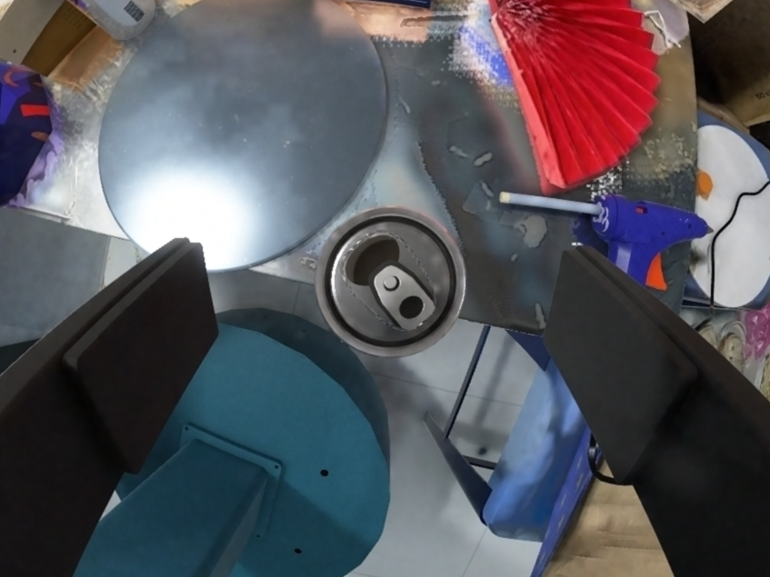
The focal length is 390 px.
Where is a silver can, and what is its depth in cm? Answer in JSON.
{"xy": [362, 292], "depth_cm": 13.2}
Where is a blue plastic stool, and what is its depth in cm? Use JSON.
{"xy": [549, 442], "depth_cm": 39.5}
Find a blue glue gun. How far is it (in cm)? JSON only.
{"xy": [643, 228], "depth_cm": 22.6}
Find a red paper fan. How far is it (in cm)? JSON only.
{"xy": [551, 25], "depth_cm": 23.6}
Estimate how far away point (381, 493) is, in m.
0.552
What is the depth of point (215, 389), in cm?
54.9
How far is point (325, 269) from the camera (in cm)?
13.0
